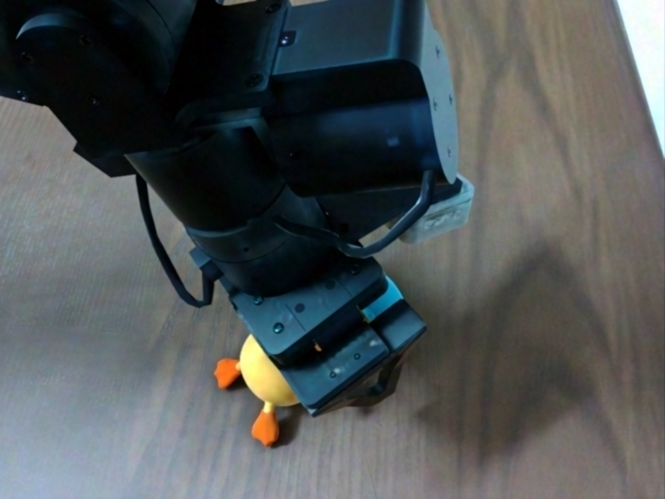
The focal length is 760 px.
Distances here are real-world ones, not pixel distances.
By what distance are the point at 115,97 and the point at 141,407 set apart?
266 mm

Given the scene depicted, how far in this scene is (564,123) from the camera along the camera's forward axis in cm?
56.0

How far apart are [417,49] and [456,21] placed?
42.2cm

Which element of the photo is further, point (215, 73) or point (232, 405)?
point (232, 405)

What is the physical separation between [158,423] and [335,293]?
169 mm

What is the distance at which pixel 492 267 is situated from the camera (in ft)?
1.61

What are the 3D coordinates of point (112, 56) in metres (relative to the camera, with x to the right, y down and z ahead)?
(-0.064, -0.056, 0.221)

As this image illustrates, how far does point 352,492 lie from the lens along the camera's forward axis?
0.41 metres

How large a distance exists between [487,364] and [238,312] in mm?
170

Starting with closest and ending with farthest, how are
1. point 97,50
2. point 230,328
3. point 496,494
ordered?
point 97,50, point 496,494, point 230,328

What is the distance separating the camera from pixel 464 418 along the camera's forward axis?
0.43 metres

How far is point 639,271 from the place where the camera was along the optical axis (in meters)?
0.48

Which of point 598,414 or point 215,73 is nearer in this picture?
point 215,73

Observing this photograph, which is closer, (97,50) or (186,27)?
(97,50)

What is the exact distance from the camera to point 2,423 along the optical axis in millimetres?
456

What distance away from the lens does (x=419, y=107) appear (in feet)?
0.82

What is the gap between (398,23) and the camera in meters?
0.25

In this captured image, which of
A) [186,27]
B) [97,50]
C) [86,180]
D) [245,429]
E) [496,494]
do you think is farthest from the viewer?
[86,180]

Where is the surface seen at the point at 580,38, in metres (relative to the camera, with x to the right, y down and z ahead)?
(0.201, -0.171, 0.612)

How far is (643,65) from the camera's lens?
0.57 metres

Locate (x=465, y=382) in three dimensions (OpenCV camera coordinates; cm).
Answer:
(7.9, 7.9, 44.7)

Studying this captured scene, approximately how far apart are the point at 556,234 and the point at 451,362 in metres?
0.12

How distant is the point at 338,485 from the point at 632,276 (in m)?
0.23
